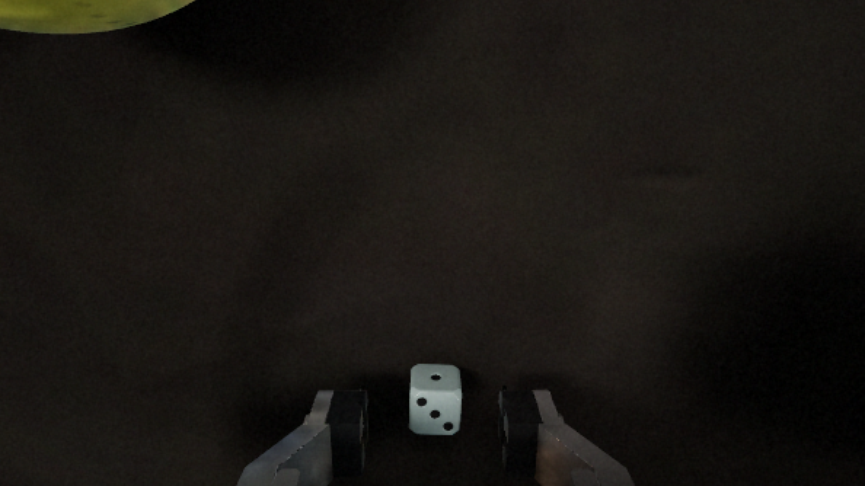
Horizontally, the surface at (472, 413) is offset from the gripper to the right.
The approach-axis offset between the TCP and the surface at (472, 413) is 13 mm.
To line up with the surface at (656, 460), the gripper must shift right.
The gripper is lined up with the surface at (452, 98) once it moves 5 mm to the right and 93 mm up.
Relative to where the jaws point in the wrist view, the surface at (656, 460) is 32 mm down.
